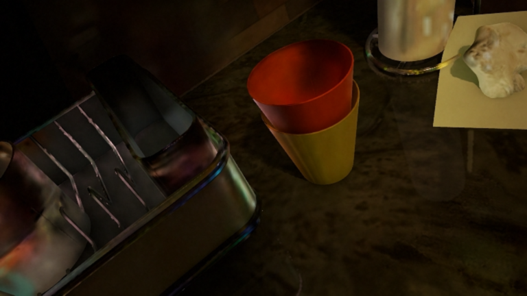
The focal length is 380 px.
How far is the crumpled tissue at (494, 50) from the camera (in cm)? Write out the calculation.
Real span ≈ 7.1 cm
Opposite edges: (494, 24), (494, 97)
Span in the image = 97 − 24 = 73 px
Distance from the camera = focal length × real span / span in the image = 380 × 7.1 / 73 = 37.0 cm
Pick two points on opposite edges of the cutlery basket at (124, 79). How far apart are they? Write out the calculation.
Real span ≈ 5.1 cm
Opposite edges: (121, 138), (176, 97)
Span in the image = √((176 − 121)² + (138 − 97)²) = 69 px
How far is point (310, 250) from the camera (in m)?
0.325
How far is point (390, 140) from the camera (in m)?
0.378
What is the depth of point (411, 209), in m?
0.320
